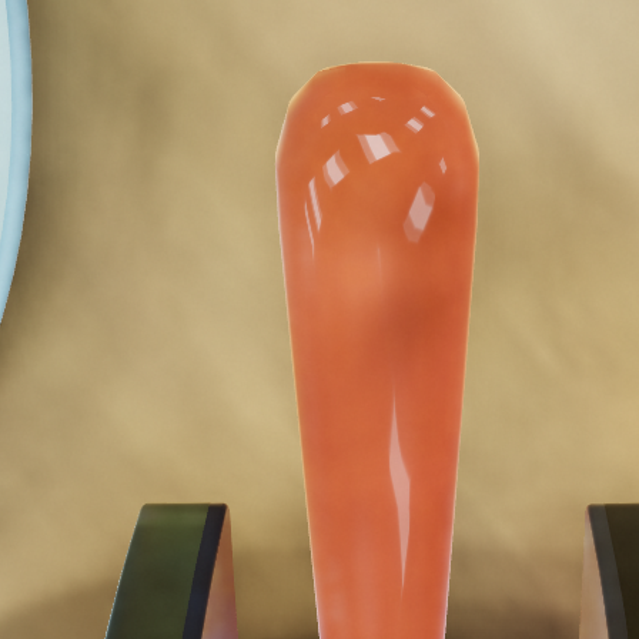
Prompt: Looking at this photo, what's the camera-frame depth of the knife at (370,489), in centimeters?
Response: Looks like 15.9 centimeters.

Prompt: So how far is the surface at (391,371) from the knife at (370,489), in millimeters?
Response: It comes to 15 millimeters.

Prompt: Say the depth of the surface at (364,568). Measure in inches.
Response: About 6.5 inches.

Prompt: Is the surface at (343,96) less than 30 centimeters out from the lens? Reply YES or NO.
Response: YES

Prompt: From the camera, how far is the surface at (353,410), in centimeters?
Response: About 15.3 centimeters from the camera.

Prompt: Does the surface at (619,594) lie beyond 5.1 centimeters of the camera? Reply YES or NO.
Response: YES

